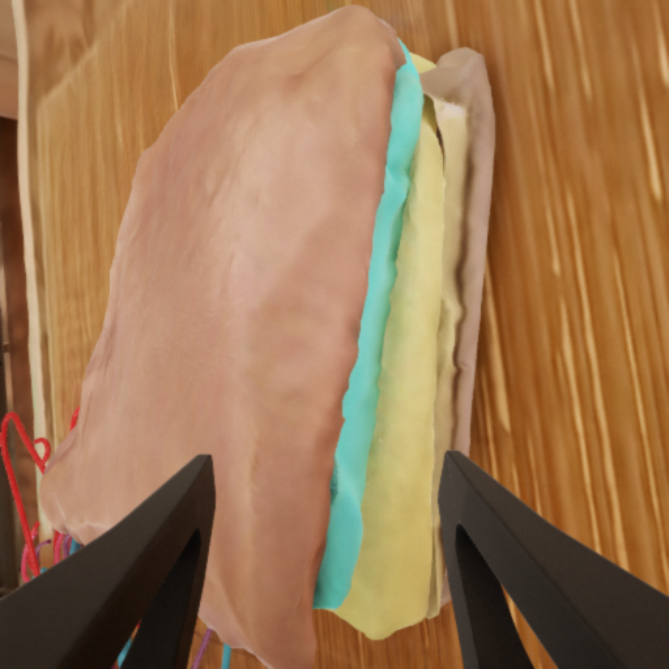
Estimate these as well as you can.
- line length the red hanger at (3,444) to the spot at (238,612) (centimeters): 54.3
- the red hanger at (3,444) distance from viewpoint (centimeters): 60.3
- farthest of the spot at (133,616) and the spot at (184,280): spot at (184,280)
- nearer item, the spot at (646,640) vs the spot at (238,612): spot at (646,640)
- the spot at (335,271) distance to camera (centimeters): 20.1
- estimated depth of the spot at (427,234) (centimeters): 24.8
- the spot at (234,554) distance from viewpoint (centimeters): 18.9
